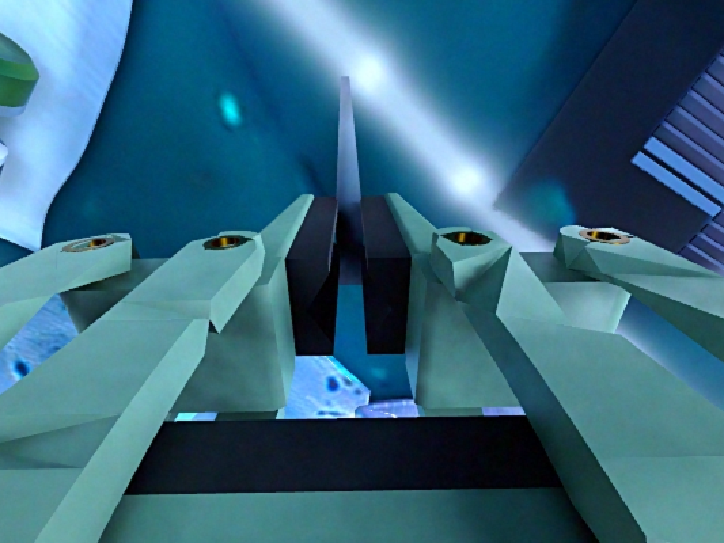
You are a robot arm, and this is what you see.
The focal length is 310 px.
I'd like the distance from the camera to the thin blue strip at pixel (685,166). Answer: In camera coordinates, the thin blue strip at pixel (685,166) has a depth of 5.4 inches.
How far away does point (57,307) sit from the point where this was shot? Answer: Point (57,307) appears at a camera distance of 6.1 inches.
How far does point (102,174) lie from the point of view of this shot? Answer: The distance from the camera to point (102,174) comes out to 5.1 inches.
Less than 1.9 inches from the camera: is that where point (344,95) is? (yes/no) Answer: no
